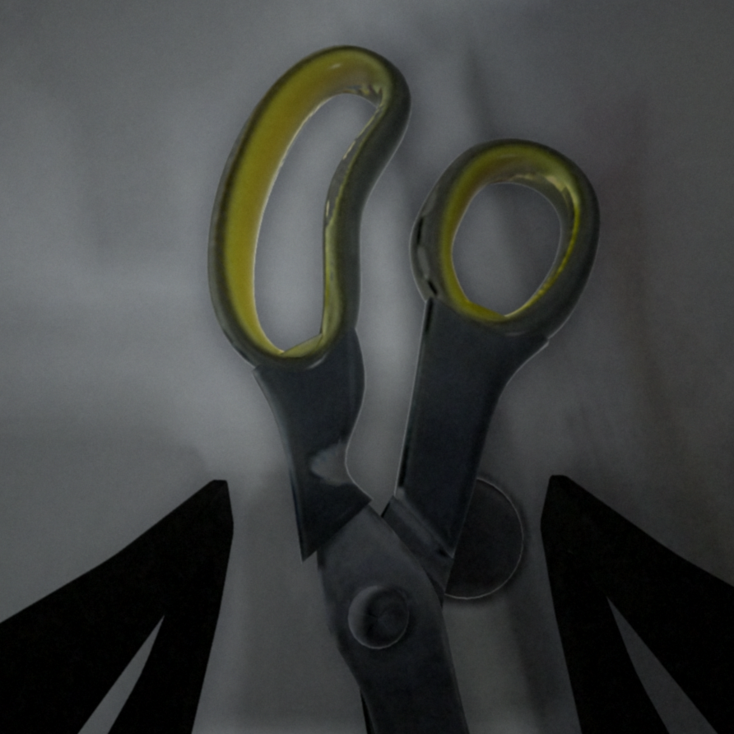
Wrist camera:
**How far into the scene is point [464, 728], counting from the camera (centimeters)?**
11.1 cm.

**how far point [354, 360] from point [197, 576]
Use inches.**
2.1 in.

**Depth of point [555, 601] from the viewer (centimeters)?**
10.8 cm.

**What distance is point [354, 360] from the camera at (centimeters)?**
12.5 cm.

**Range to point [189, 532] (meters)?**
0.093 m.

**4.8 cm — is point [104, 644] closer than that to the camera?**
No.

